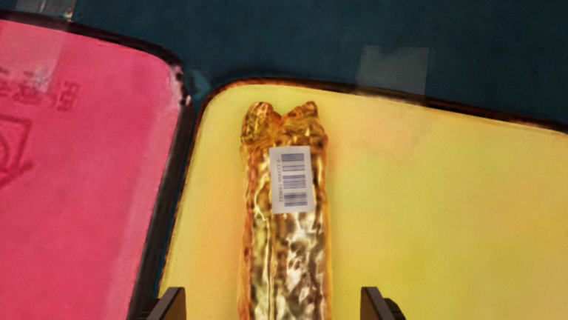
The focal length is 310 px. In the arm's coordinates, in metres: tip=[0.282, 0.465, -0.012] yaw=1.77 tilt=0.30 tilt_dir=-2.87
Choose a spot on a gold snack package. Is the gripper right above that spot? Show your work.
Gold snack package: pixel (281, 214)
Spot straight below the gripper: (274, 291)
Offset right in the image ≈ 0.003 m
Offset up in the image ≈ 0.041 m
Image right, in the arm's axes = (cos(yaw), sin(yaw)) = (cos(1.77), sin(1.77)) = (-0.198, 0.980)
Image up, in the arm's axes = (-sin(yaw), cos(yaw)) = (-0.980, -0.198)
Move = offset right * image right + offset up * image up = 0.003 * (-0.198, 0.980) + 0.041 * (-0.980, -0.198) = (-0.041, -0.005) m
New position = tip + move = (0.282, 0.465) + (-0.041, -0.005) = (0.241, 0.460) m
Distance to move = sqrt((-0.041)^2 + (-0.005)^2) = 0.041 m
Lined up (within 0.02 m)? 0.041 >= 0.02, so no
